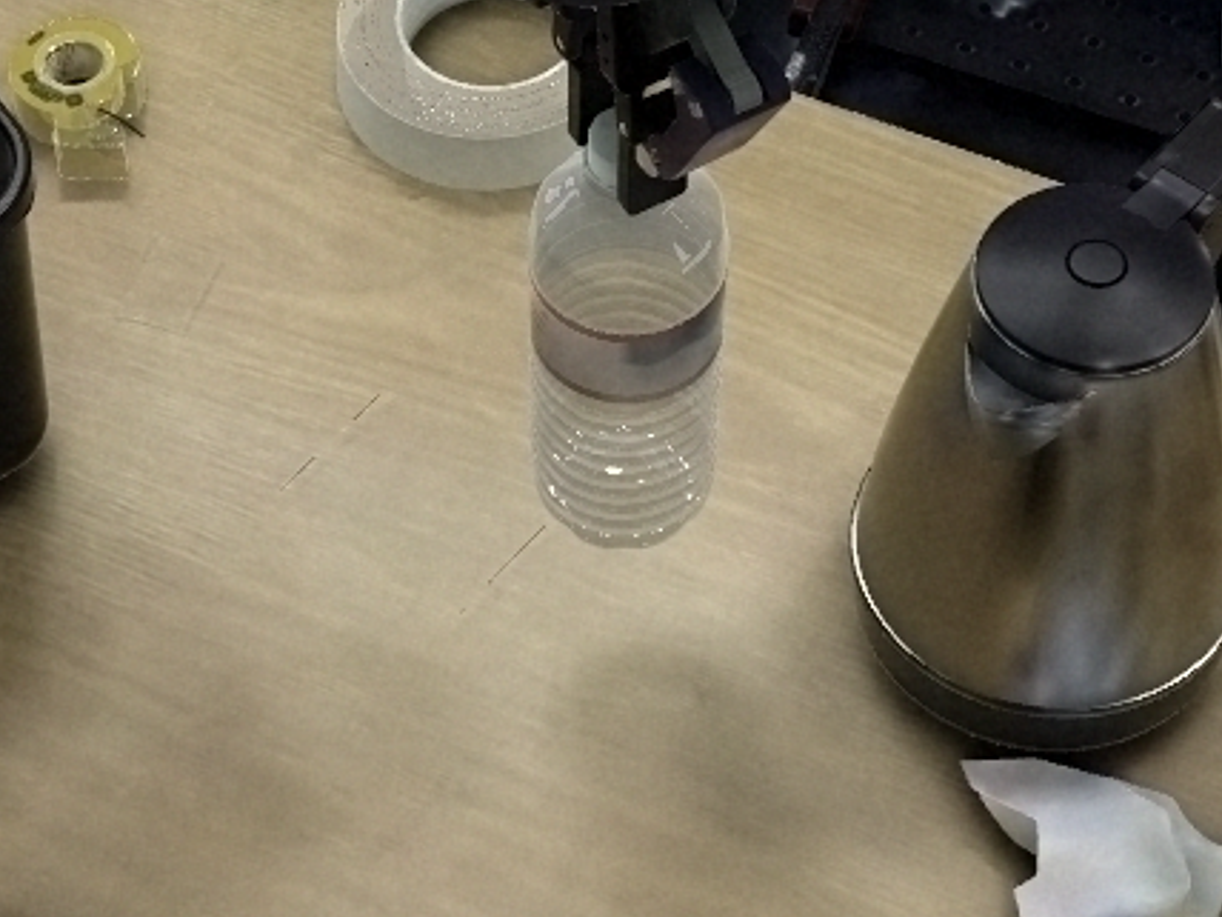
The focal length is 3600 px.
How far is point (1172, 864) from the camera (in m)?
1.21
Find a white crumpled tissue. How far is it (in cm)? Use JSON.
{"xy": [1160, 898], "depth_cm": 120.2}
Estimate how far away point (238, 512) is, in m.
1.34
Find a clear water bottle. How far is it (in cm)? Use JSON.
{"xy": [620, 281], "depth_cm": 112.0}
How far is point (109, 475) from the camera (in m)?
1.36
